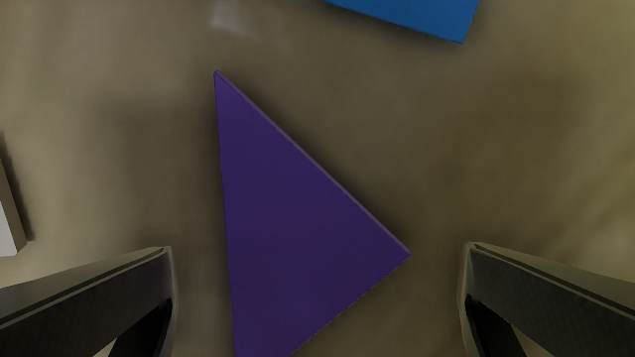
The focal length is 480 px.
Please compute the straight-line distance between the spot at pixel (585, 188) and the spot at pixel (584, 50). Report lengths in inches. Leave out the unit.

1.2

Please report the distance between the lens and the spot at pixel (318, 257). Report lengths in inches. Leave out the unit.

4.2

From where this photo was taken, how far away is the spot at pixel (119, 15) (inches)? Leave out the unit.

3.6

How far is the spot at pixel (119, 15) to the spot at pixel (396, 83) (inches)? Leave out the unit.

2.2

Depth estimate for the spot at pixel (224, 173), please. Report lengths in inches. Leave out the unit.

3.9

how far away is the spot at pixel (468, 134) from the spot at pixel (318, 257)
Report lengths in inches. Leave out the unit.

1.6

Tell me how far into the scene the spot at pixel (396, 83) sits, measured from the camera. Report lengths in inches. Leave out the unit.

3.8

